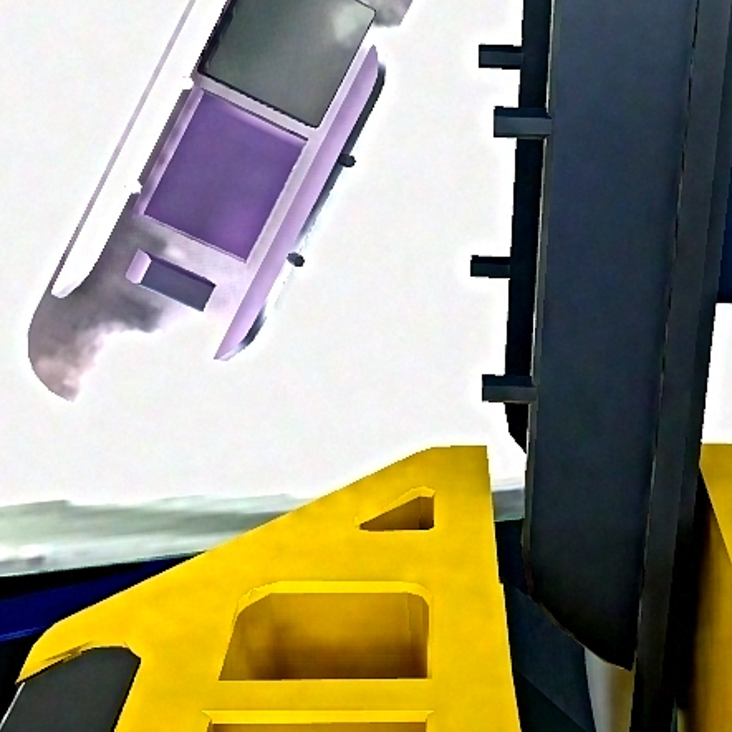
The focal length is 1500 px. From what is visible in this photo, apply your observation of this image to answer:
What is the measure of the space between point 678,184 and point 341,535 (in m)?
0.029

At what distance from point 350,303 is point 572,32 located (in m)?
0.164

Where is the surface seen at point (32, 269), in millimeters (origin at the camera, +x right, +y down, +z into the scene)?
(-49, -14, 222)

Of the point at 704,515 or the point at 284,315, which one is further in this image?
the point at 284,315

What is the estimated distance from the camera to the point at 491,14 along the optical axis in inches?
9.50

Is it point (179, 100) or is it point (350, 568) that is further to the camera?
point (179, 100)

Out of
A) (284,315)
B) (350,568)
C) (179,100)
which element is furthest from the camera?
(284,315)

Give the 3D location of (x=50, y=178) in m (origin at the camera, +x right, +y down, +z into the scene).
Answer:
(-0.045, -0.027, 0.219)

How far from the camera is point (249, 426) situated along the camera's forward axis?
24.4 cm

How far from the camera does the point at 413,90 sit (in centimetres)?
23.9

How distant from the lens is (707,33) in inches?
3.19

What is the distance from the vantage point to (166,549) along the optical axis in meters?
0.243

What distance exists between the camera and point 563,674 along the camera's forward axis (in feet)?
2.339

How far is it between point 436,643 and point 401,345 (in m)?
0.173

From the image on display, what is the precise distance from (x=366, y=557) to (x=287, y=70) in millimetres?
146

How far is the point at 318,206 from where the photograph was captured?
0.740ft

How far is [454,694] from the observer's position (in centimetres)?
7.4

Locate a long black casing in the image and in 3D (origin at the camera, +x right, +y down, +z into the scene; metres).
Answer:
[635, 201], at (0.015, -0.009, 0.085)
